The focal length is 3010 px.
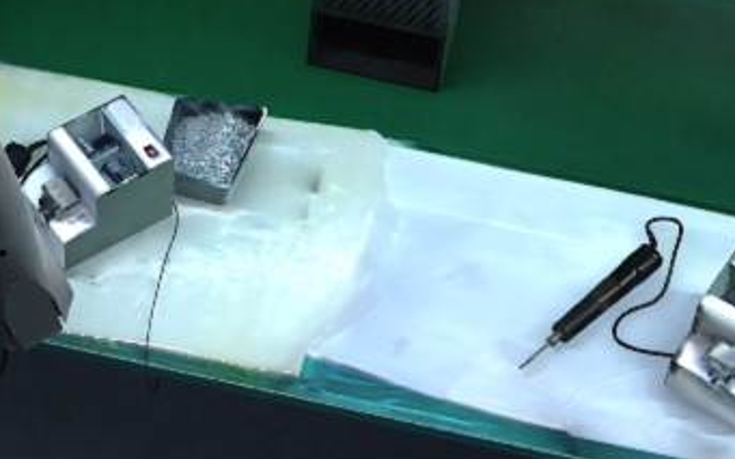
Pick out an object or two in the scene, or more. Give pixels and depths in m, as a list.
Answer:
- grey screw feeder (72, 179): 4.058 m
- black housing (367, 1): 4.227 m
- electric screwdriver (608, 291): 4.104 m

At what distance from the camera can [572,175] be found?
4293 millimetres

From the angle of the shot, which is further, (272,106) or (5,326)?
(272,106)

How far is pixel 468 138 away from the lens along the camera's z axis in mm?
4317

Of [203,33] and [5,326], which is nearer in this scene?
[5,326]

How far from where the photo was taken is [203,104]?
421.3 cm

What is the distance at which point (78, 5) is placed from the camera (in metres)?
4.41

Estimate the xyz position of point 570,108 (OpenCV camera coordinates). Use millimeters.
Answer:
(293, -174, 4362)

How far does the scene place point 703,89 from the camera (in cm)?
439.9

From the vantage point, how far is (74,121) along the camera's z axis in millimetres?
4071

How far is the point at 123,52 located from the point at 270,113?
23.5 centimetres

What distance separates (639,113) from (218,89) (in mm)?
608

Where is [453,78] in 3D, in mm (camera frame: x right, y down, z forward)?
(125, -219, 4378)

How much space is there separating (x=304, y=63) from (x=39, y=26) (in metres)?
0.39

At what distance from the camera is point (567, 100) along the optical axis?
4.37 metres

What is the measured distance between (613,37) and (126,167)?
2.645ft

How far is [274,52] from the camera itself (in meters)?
4.38
